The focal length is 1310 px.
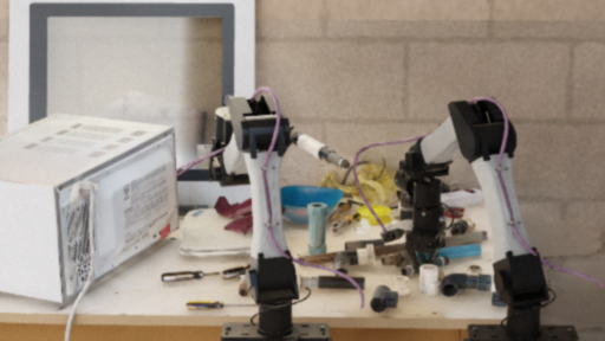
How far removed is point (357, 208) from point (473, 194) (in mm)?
311

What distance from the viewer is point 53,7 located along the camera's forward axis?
3224mm

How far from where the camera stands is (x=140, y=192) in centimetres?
279.3

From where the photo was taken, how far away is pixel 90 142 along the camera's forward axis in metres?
2.841

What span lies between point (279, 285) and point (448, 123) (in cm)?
47.3

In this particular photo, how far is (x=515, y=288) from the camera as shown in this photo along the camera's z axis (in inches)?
93.82

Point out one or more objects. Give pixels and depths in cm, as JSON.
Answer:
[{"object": "dark grey tee fitting", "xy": [382, 294], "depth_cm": 262.3}, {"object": "yellow screwdriver", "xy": [202, 304], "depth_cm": 262.0}]

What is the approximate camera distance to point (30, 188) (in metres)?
2.577

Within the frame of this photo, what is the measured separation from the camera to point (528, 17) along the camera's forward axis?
10.603 feet

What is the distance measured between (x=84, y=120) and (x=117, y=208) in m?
0.375

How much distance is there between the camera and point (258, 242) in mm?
2397

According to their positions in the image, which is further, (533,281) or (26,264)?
(26,264)

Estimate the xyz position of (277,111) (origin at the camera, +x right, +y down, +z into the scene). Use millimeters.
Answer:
(-46, -106, 2368)

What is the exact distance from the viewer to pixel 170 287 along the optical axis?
2.750m

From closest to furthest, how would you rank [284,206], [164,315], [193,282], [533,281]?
[533,281], [164,315], [193,282], [284,206]

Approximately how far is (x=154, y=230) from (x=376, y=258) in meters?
0.499

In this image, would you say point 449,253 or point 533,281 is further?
point 449,253

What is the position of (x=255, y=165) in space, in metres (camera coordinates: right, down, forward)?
(-0.085, -0.010, 2.383)
